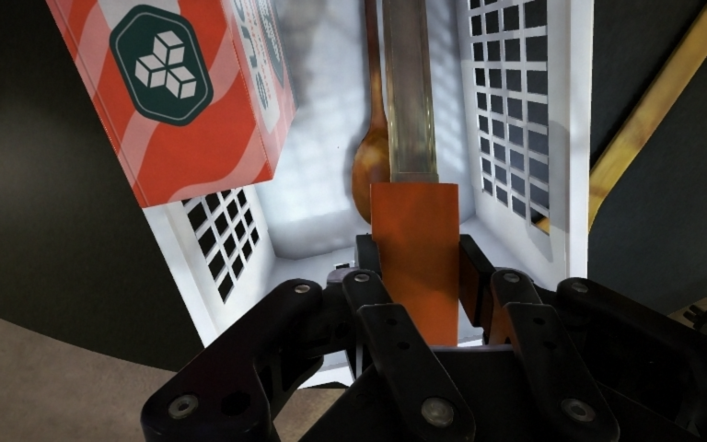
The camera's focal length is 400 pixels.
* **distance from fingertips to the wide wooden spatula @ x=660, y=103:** 22.8 centimeters.
